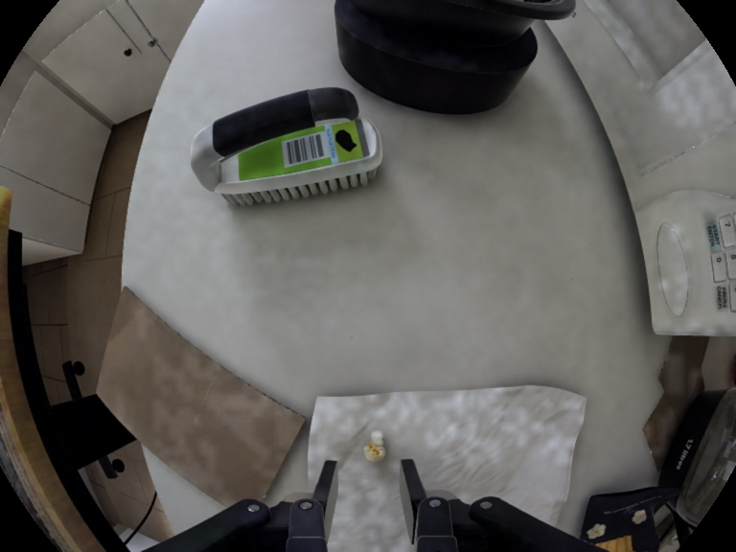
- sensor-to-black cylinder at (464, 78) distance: 136 mm
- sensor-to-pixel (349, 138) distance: 143 mm
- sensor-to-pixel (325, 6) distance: 193 mm
